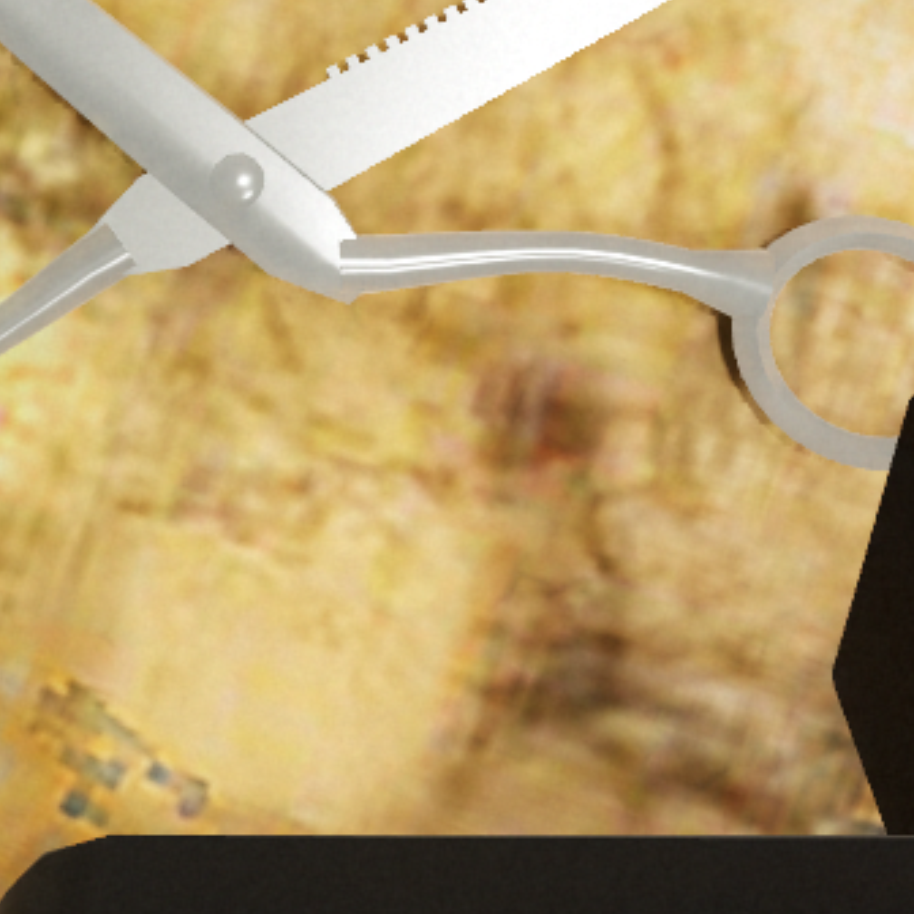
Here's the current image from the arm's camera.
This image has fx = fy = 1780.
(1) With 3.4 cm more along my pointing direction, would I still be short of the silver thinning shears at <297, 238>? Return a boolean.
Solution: true
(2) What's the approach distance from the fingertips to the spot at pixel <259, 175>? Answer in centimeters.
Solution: Approximately 5.3 cm.
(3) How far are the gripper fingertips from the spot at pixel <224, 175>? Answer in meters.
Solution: Something like 0.054 m.
